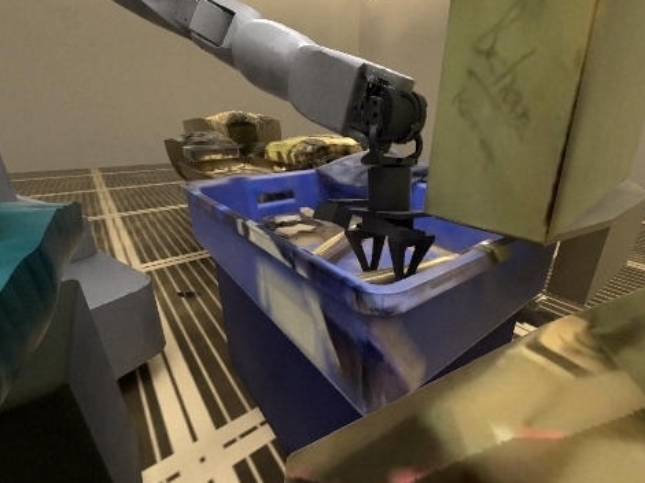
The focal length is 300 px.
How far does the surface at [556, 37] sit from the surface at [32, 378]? ~53.1 cm
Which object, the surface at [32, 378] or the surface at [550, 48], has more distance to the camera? the surface at [32, 378]
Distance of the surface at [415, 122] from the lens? ~35.9 cm
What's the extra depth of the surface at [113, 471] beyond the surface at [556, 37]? ~20.2 cm
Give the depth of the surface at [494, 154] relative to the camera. ~24.5 cm
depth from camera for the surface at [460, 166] ~27.4 cm
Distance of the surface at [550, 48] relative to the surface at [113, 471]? ~61.5 cm
